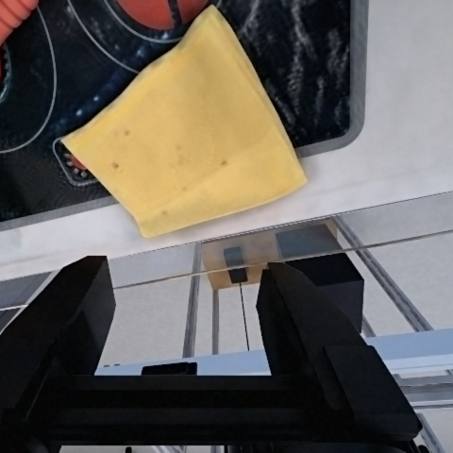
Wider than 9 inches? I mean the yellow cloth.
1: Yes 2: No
2
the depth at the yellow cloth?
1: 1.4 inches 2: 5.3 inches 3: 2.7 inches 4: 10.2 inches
2
